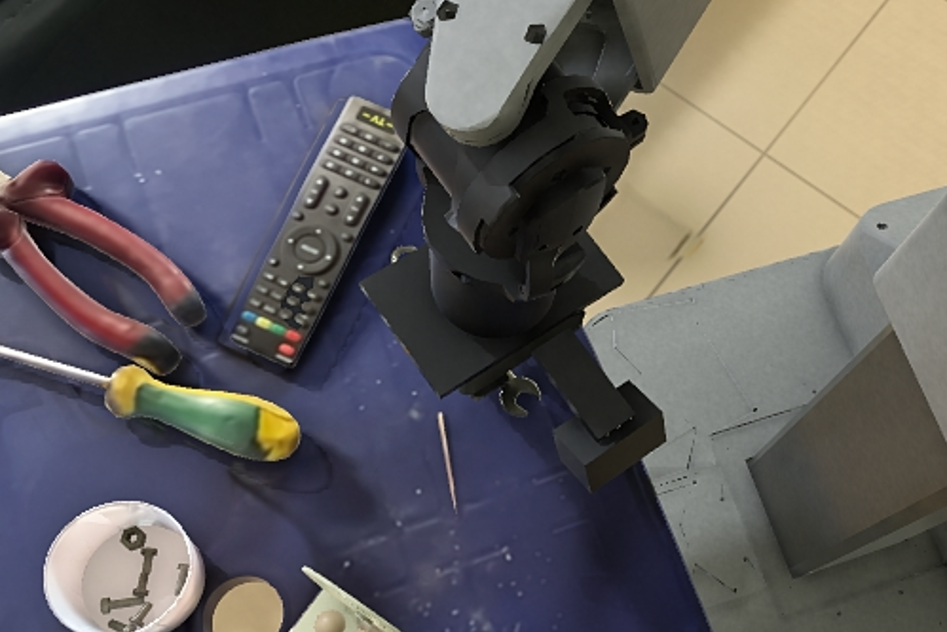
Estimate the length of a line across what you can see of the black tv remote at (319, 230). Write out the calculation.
Real size ≈ 4.2 cm
Edge pixels: (288, 214), (354, 248)
Size in the image = √((354 − 288)² + (248 − 214)²) = 74 px
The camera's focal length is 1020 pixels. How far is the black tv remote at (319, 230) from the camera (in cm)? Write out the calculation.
Depth = focal length × real size / size in the image = 1020 × 4.2 / 74 = 57.9 cm
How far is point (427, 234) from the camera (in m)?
0.40
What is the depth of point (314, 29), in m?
1.18
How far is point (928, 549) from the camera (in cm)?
99.0
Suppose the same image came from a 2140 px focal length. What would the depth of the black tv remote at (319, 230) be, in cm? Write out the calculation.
Depth = focal length × real size / size in the image = 2140 × 4.2 / 74 = 121.5 cm
